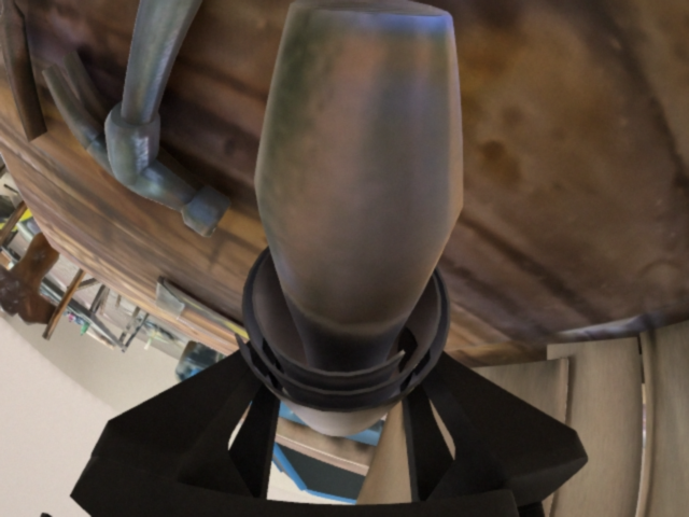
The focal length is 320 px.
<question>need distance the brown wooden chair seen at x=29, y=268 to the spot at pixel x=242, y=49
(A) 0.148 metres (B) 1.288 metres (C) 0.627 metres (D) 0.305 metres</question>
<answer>(B)</answer>
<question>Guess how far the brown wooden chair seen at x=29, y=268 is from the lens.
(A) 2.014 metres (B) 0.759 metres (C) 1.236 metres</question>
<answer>(B)</answer>
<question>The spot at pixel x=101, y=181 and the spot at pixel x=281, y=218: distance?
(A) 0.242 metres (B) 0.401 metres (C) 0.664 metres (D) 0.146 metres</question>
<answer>(A)</answer>
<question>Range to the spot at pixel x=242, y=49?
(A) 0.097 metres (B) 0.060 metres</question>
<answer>(A)</answer>
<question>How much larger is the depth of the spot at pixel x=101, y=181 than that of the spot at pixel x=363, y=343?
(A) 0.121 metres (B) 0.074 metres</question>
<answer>(A)</answer>
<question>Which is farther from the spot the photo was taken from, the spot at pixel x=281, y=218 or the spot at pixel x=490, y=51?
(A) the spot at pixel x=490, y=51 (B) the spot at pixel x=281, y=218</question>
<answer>(A)</answer>
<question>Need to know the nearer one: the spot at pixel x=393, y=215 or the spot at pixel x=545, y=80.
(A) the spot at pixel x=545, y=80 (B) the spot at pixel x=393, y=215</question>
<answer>(B)</answer>
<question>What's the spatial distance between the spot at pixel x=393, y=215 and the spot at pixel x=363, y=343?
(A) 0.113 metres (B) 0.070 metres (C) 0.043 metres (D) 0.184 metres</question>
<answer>(C)</answer>
